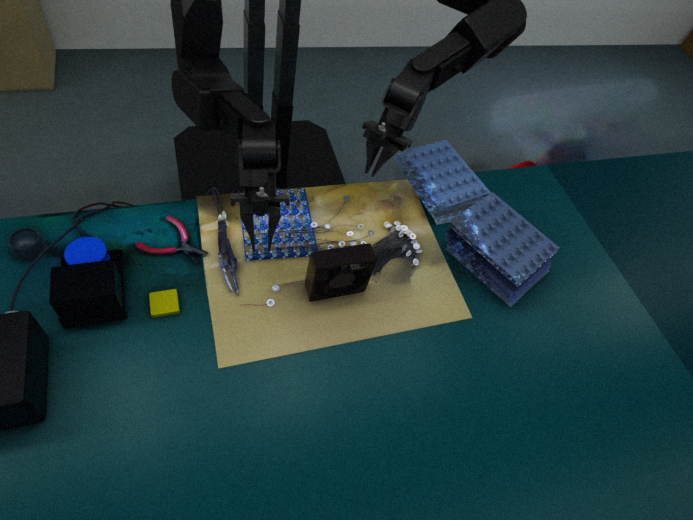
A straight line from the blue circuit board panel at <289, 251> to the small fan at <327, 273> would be 5.5 inches long.
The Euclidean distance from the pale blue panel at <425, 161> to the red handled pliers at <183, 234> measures 23.2 inches.
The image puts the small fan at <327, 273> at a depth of 35.7 inches.
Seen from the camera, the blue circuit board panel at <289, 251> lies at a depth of 39.7 inches.
